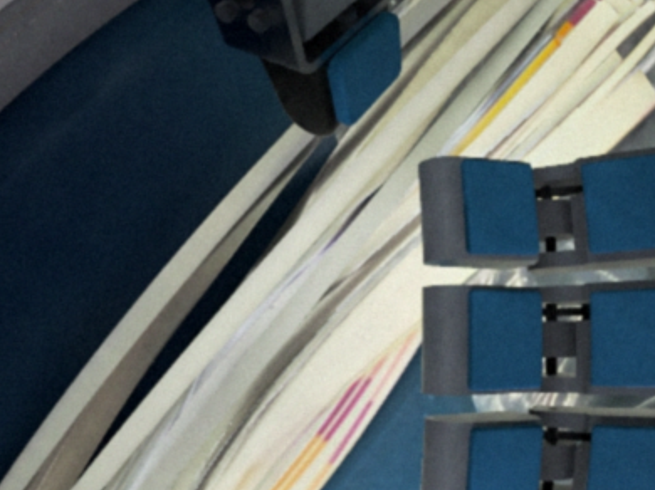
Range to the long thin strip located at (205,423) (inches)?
roughly 8.3in
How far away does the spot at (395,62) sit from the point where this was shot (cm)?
roughly 10.9cm
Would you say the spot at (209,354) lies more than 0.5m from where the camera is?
no
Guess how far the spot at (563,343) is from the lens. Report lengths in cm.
roughly 11.7cm
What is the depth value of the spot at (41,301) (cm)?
roughly 23.3cm
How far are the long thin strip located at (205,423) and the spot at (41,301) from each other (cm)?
roughly 10.7cm
